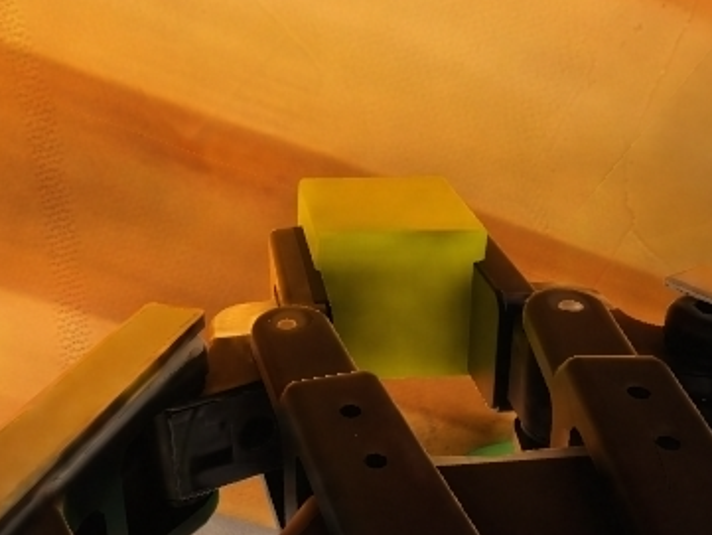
(1) The surface at [498, 431] is it farther from camera than the surface at [373, 267]? Yes or no?
Solution: Yes.
(2) I'm checking: the yellow cube located at [383, 263] further than 6 centimeters from the camera? Yes or no?
Solution: Yes.
(3) Can you tell how far the surface at [263, 413] is from the camera?
Solution: 12 centimeters.
